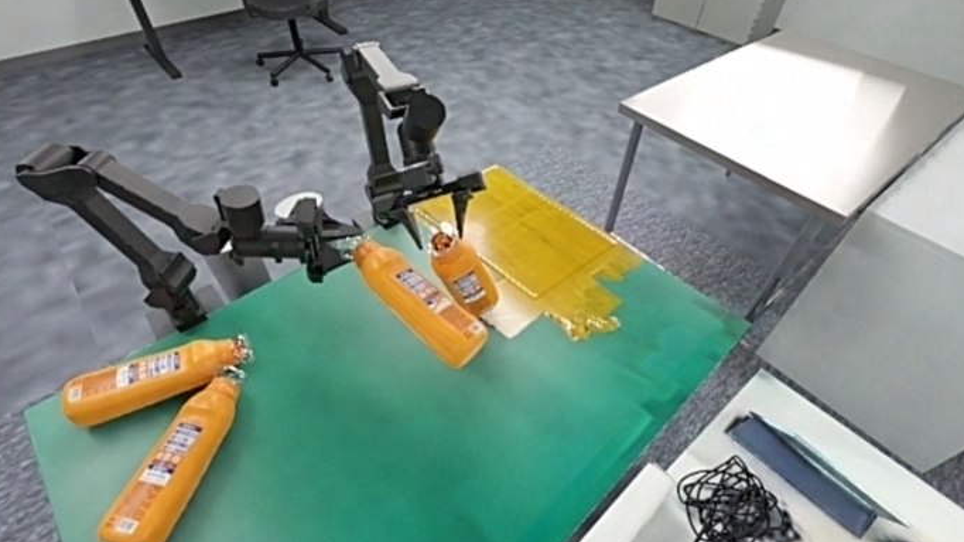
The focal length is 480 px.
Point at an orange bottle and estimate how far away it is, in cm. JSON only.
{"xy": [159, 507], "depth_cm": 70.7}
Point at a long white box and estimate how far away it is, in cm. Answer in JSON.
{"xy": [632, 521], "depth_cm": 72.3}
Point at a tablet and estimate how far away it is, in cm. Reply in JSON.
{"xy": [830, 491], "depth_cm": 79.7}
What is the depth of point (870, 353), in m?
1.533
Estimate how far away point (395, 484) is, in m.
0.799
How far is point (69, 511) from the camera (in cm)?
75.8
